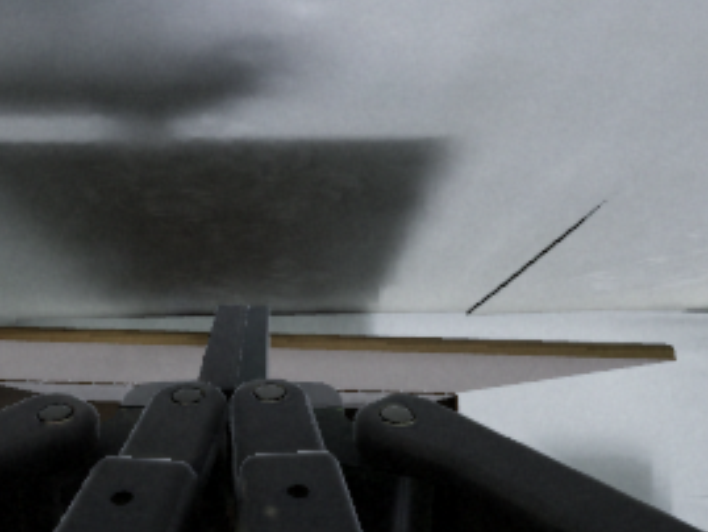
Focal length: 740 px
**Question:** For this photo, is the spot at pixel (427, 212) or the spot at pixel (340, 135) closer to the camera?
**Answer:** The spot at pixel (340, 135).

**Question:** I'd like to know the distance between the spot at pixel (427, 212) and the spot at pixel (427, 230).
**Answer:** 0.032 m.

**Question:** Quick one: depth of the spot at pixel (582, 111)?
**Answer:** 0.251 m.

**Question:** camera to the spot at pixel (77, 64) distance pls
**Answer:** 0.199 m.

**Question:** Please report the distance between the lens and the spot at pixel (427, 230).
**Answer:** 0.383 m.

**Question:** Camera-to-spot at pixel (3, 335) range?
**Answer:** 0.172 m.

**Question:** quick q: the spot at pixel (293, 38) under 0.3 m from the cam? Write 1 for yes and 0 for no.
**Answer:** 1

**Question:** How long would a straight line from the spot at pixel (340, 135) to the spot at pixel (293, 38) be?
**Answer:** 0.068 m.

